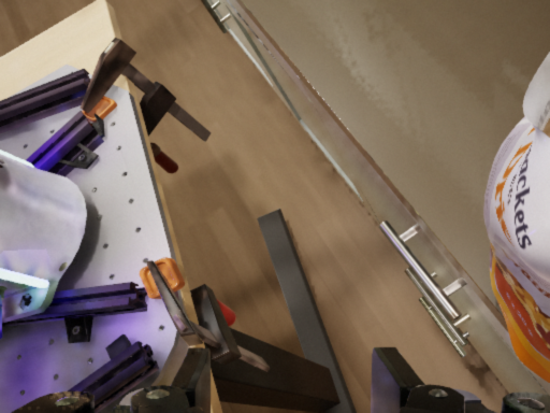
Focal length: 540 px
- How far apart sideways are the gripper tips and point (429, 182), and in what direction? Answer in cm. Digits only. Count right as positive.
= 13.3
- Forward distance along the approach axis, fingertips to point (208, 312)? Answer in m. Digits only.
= 0.410
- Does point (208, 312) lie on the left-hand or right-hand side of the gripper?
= left
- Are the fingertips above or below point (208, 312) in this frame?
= Below.
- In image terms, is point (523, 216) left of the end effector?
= No.
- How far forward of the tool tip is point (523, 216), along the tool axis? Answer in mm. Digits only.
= 44
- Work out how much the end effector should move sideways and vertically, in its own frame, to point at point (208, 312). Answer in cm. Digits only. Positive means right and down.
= (-7.6, 7.0)
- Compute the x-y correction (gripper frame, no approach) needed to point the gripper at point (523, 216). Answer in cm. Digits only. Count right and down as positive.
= (9.2, -4.9)
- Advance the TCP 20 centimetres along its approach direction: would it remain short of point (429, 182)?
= Yes.
